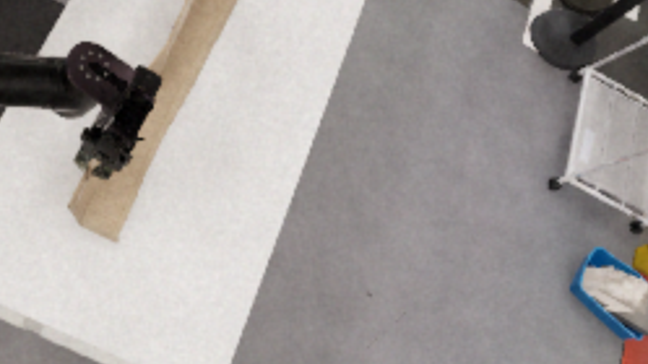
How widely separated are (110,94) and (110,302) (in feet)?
1.613

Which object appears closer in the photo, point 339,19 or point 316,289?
point 339,19

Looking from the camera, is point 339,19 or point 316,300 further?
point 316,300

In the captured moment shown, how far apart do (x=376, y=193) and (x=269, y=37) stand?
1044 mm

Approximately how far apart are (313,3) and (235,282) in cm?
72.2

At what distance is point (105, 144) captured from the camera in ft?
3.547

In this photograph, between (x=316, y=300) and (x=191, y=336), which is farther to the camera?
(x=316, y=300)

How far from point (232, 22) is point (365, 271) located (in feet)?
3.648

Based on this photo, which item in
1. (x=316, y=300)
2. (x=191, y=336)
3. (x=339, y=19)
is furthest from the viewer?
(x=316, y=300)

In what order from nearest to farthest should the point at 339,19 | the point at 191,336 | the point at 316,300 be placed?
the point at 191,336 < the point at 339,19 < the point at 316,300

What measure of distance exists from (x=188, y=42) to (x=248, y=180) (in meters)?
0.336

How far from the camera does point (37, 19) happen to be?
1.977m

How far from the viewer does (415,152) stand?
2.763 m

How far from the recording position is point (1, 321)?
1950mm

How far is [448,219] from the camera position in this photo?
2716mm

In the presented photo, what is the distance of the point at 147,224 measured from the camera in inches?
55.90

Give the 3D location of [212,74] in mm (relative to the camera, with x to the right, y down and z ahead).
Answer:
(-246, -236, 1606)

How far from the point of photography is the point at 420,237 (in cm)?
263.8

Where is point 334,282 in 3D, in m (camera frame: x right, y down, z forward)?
(0.032, 0.331, 2.436)

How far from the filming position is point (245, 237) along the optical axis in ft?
4.911

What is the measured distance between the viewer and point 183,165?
1.499m

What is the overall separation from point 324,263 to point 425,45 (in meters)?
1.028

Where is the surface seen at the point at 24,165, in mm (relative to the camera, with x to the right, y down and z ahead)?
(-579, -35, 1362)
